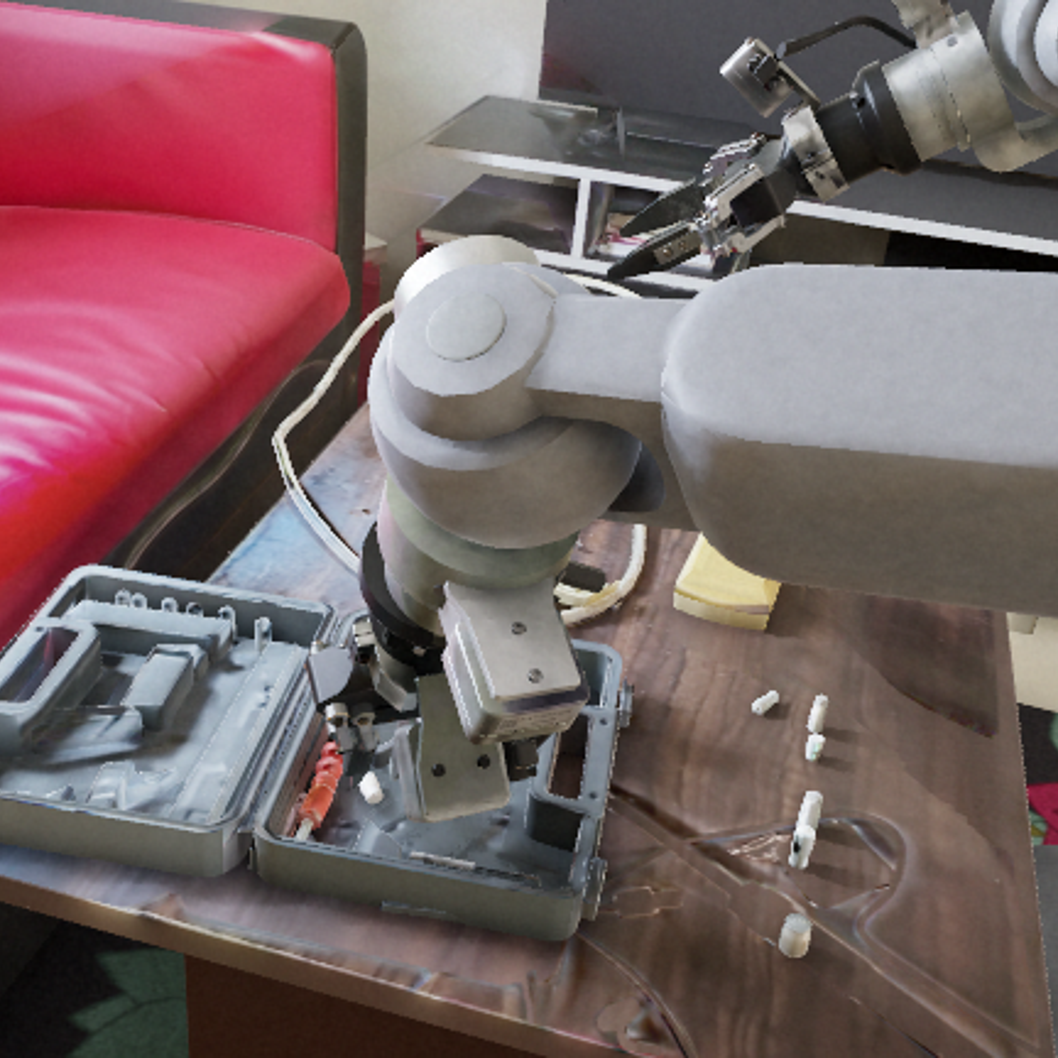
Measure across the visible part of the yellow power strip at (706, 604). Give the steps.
Physical span: about 6.2 cm
Opposite edges: (673, 596), (767, 619)
Apparent span = sqrt((767 - 673)^2 + (619 - 596)^2) = 97 px
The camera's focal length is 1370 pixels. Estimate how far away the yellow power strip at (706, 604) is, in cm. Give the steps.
Depth = focal length * physical span / apparent span = 1370 * 6.2 / 97 = 87.6 cm
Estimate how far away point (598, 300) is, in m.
0.43
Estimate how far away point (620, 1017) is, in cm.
61.6
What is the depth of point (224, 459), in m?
1.38
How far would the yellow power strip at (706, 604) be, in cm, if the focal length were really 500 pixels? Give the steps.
Depth = focal length * physical span / apparent span = 500 * 6.2 / 97 = 32.0 cm
